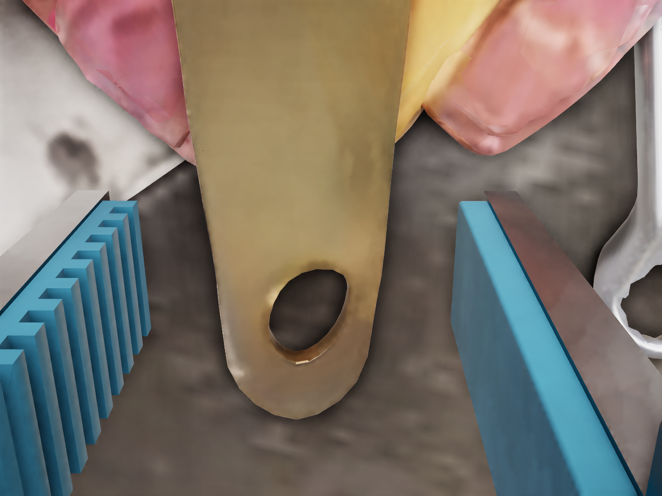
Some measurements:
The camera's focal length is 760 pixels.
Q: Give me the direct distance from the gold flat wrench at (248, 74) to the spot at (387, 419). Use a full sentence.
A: Taking depth into account, the gold flat wrench at (248, 74) and the spot at (387, 419) are 0.060 metres apart.
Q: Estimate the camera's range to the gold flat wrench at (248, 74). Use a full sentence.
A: The gold flat wrench at (248, 74) has a depth from the camera of 0.077 metres.
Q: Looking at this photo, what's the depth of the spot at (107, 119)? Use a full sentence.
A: The spot at (107, 119) is at a depth of 0.101 metres.
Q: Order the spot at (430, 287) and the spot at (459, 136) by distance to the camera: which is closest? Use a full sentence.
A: Weighing the spot at (430, 287) against the spot at (459, 136) for camera distance, the nearer is the spot at (459, 136).
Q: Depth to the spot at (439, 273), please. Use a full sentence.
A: The spot at (439, 273) appears at a camera distance of 0.108 metres.
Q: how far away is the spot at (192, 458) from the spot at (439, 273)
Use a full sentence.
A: The actual distance between the spot at (439, 273) and the spot at (192, 458) is close to 0.049 metres.
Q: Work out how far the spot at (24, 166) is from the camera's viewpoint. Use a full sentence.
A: The camera is separated from the spot at (24, 166) by 0.103 metres.
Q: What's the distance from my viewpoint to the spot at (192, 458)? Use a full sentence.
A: In camera coordinates, the spot at (192, 458) has a depth of 0.119 metres.
